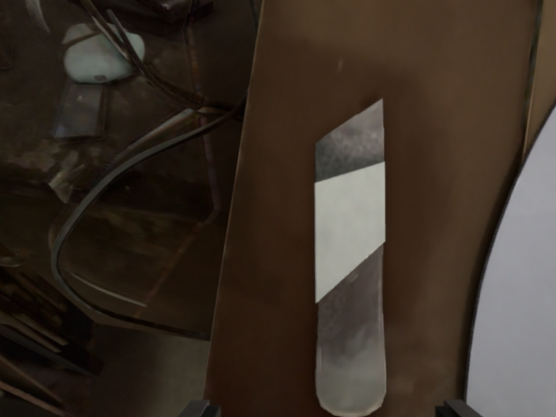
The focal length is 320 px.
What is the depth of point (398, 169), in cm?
14.7
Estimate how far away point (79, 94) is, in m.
0.212
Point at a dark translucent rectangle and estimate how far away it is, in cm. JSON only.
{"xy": [75, 127], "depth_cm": 19.2}
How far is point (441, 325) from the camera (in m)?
0.148
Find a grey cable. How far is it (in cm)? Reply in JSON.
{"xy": [74, 293], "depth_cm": 21.6}
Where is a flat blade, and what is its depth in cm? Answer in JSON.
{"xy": [345, 341], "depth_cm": 14.5}
